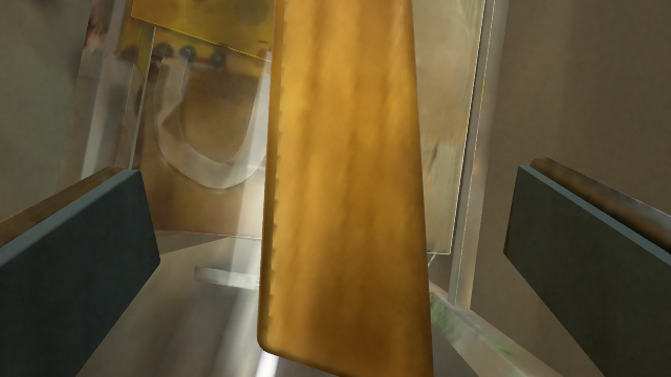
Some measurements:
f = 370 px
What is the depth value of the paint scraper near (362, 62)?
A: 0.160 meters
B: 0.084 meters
B: 0.084 meters
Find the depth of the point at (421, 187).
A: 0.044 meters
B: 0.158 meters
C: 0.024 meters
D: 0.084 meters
D: 0.084 meters
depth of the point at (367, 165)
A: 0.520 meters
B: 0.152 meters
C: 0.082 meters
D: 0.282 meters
C: 0.082 meters
